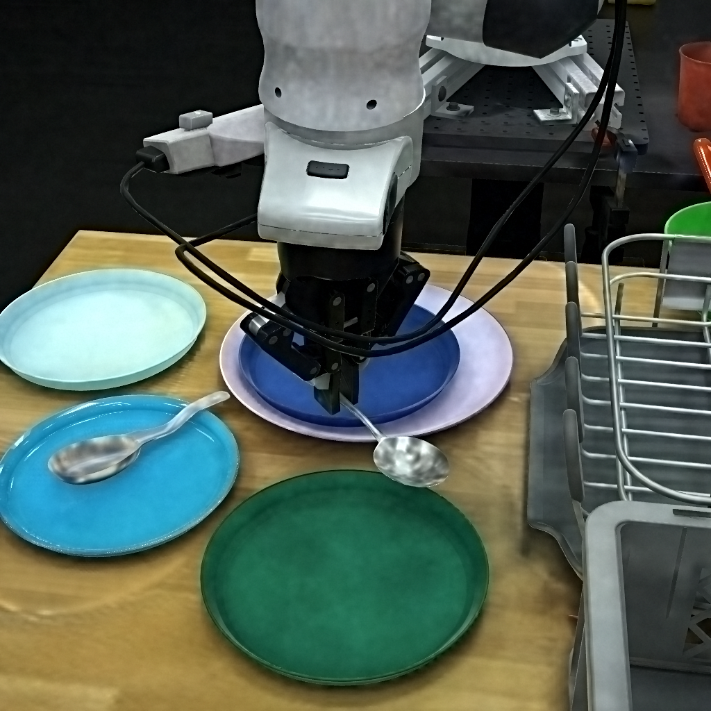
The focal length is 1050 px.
Estimate depth: the dish rack at pixel (602,427). I need it in centimetres. Just the number. 73.7
How far back from the lens is the silver serving spoon at pixel (121,453) in centimetres? Just the number. 79.7
What distance separates the spot at pixel (279,114) from the silver serving spoon at pixel (121,453) in centimetres? Just the number. 35.4
